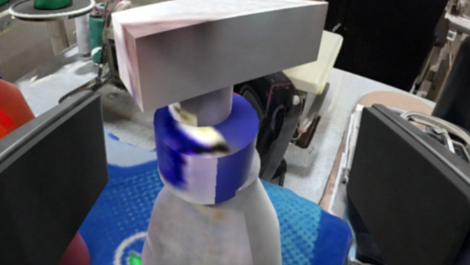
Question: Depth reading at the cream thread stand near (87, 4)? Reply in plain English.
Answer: The range from the camera to the cream thread stand near (87, 4) is 383 millimetres.

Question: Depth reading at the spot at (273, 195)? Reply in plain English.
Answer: The range from the camera to the spot at (273, 195) is 315 millimetres.

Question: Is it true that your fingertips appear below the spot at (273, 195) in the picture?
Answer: No.

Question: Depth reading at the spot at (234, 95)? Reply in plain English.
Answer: The range from the camera to the spot at (234, 95) is 97 millimetres.

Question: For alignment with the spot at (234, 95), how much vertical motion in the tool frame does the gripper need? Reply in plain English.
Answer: In gripper coordinates, the vertical delta from the gripper's pointing axis to the spot at (234, 95) is 12 millimetres up.

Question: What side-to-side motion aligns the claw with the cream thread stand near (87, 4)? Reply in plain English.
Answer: To be in line with the cream thread stand near (87, 4), the fingertips should slide 182 millimetres left.

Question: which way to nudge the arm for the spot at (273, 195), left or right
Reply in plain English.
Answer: Aligning the TCP with the spot at (273, 195) requires a shift to the right.

